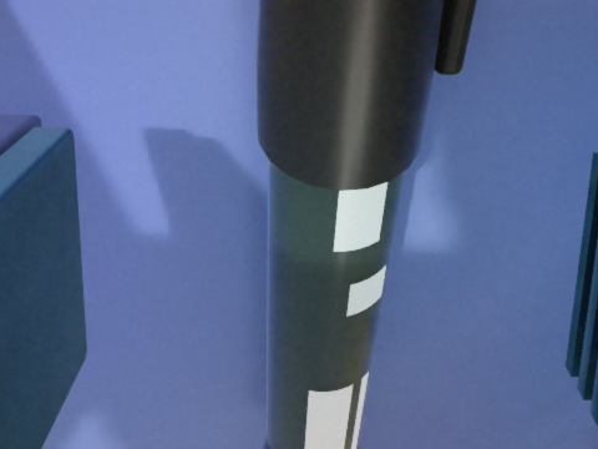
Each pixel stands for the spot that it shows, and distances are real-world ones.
The spot at pixel (23, 193) and the spot at pixel (371, 220) are 48 mm apart.
As the crow flies, the spot at pixel (336, 260) to the spot at pixel (588, 246) is 37 mm.
Depth-wise, of the spot at pixel (588, 246) and the spot at pixel (344, 210), the nearer is the spot at pixel (588, 246).
